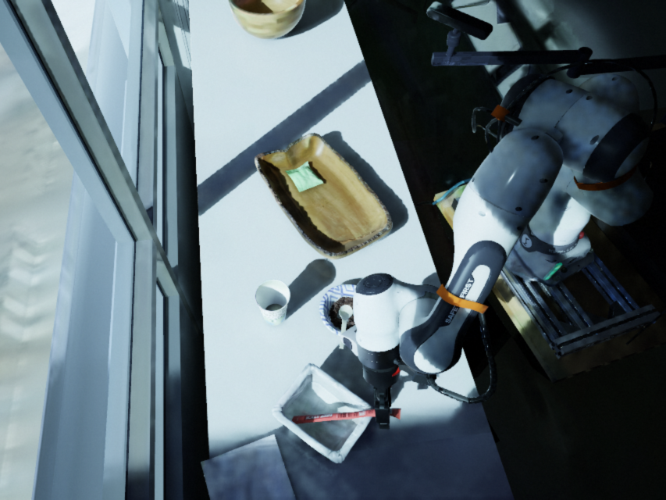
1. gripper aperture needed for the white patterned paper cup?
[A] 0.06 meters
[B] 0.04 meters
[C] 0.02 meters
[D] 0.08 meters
D
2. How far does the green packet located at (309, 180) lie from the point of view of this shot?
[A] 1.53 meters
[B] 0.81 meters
A
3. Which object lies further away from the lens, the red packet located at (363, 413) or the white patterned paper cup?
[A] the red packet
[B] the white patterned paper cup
B
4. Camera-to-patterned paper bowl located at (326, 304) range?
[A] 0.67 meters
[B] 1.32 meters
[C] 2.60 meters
B
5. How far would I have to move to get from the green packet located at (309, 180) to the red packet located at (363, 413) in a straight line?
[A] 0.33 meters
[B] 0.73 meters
B
